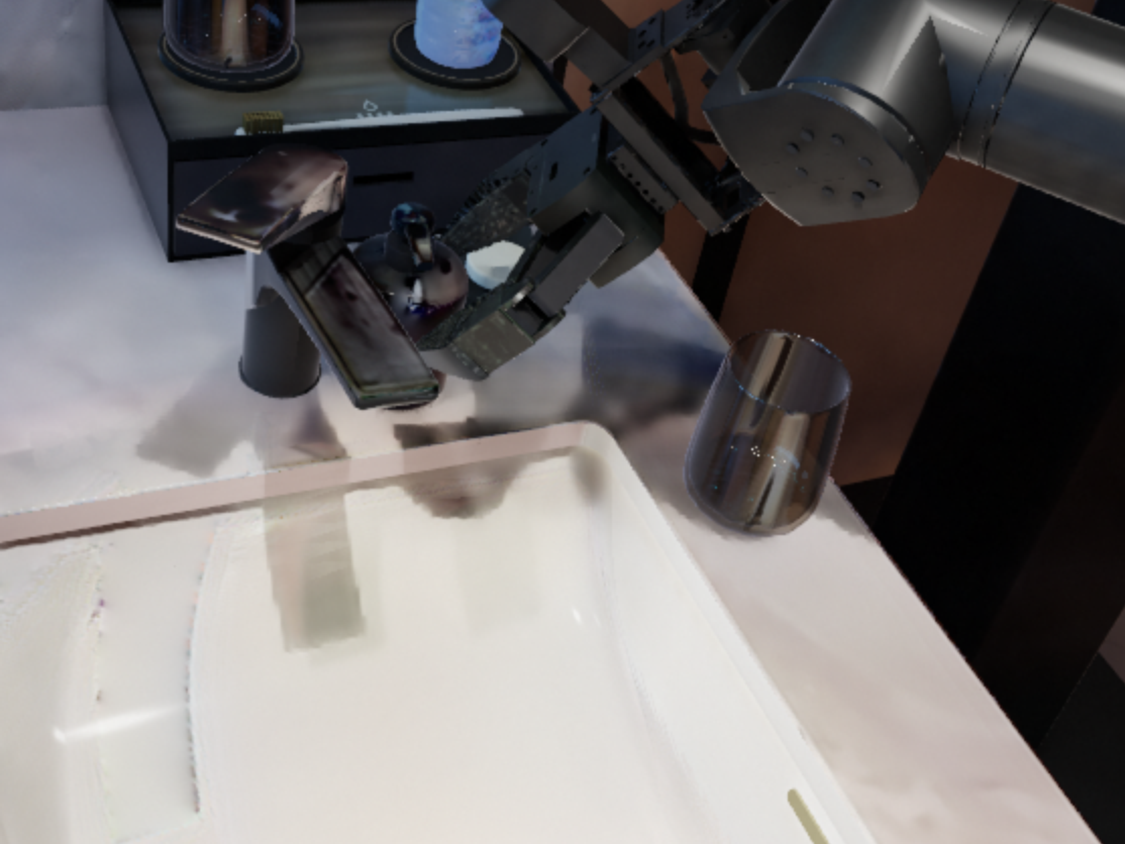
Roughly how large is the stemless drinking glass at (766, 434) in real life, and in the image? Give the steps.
Real span ≈ 11.3 cm
Endpoints: (735, 530), (800, 335)
Apparent span = √((800 - 735)² + (530 - 335)²) = 206 px
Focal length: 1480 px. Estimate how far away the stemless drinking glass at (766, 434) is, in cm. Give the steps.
Depth = focal length · real span / apparent span = 1480 · 11.3 / 206 = 81.2 cm
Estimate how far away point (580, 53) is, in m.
0.70
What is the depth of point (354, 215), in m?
0.94
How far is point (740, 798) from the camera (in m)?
0.78
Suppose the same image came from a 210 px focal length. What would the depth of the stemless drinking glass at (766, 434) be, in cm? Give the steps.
Depth = focal length · real span / apparent span = 210 · 11.3 / 206 = 11.5 cm
